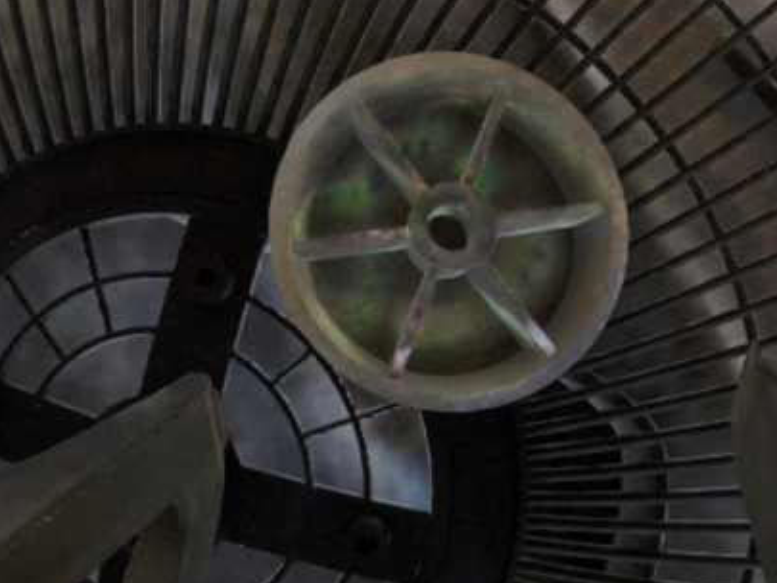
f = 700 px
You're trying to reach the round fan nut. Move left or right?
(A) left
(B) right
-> A
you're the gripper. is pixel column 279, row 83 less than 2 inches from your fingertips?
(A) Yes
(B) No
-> B
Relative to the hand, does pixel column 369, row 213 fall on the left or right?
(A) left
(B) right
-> A
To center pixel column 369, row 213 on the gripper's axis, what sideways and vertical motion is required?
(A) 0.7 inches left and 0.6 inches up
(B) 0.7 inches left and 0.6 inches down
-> A
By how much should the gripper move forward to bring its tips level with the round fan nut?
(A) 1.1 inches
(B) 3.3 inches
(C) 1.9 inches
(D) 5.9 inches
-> A
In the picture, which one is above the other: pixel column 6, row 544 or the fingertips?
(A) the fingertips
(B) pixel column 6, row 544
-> A
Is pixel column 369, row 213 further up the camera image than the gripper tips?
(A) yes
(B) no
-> A
